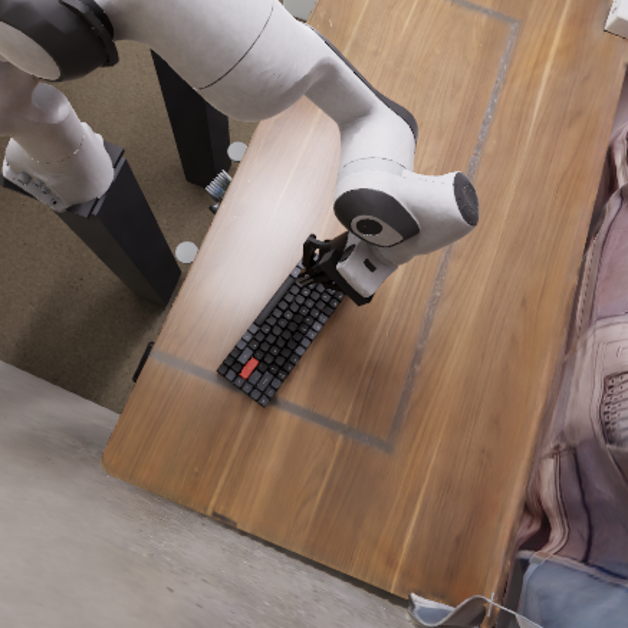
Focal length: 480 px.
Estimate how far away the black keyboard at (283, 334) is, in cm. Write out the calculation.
Physical size: about 11.2 cm
Opposite edges: (258, 315), (305, 351)
Apparent size = sqrt((305 - 258)^2 + (351 - 315)^2) = 59 px
Distance = focal length * physical size / apparent size = 480 * 11.2 / 59 = 91.1 cm
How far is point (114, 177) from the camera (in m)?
1.012
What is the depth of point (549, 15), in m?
1.164
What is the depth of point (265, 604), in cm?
59.5
